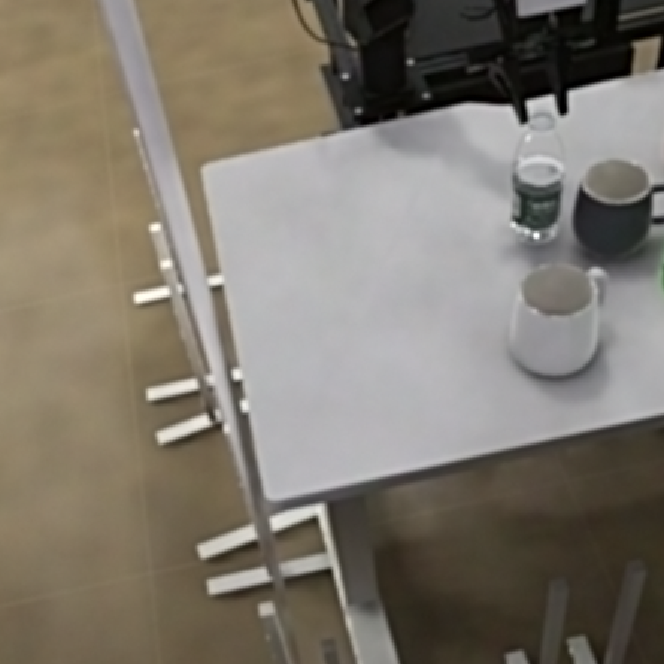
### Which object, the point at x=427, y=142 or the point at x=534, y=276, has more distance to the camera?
It's the point at x=427, y=142.

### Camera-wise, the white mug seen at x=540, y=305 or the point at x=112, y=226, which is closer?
The white mug seen at x=540, y=305 is in front.

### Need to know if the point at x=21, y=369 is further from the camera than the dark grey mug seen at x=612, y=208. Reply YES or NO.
YES.

